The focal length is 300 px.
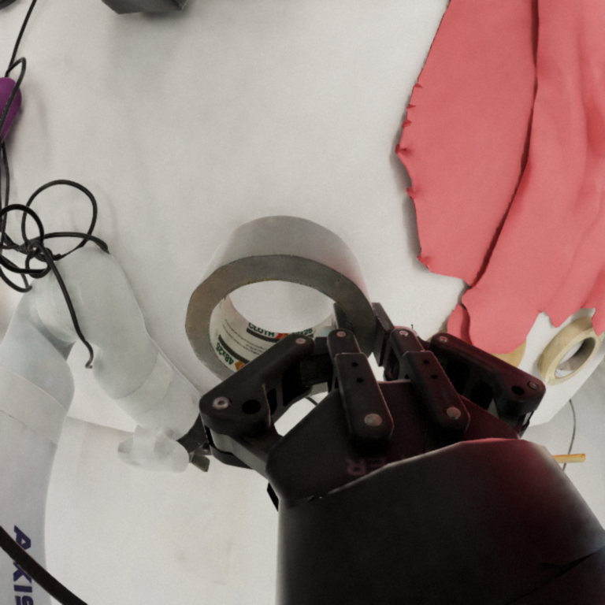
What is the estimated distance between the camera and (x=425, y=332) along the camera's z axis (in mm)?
272

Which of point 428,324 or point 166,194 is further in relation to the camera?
point 428,324

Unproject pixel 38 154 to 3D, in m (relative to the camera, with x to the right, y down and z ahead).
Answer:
(-0.222, -0.124, 0.155)

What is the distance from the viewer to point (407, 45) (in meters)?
0.13

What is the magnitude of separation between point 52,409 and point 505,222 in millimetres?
351

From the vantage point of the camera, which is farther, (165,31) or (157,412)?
(157,412)

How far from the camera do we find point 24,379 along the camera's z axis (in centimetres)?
12.0

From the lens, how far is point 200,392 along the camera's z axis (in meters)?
0.33

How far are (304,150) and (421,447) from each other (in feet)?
0.58

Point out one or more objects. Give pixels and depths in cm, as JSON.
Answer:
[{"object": "grey tape roll", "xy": [335, 261], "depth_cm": 13.5}, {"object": "cream tape roll", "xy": [545, 365], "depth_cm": 29.3}]

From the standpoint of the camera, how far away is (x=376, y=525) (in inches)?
1.40

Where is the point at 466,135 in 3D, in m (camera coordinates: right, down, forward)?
(0.112, -0.114, 0.158)

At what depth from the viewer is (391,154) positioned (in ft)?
0.57

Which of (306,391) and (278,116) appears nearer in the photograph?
(306,391)

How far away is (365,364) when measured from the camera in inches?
3.96

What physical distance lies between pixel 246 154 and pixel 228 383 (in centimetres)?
14.9

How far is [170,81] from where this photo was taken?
5.54 inches

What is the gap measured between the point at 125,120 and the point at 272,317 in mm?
200
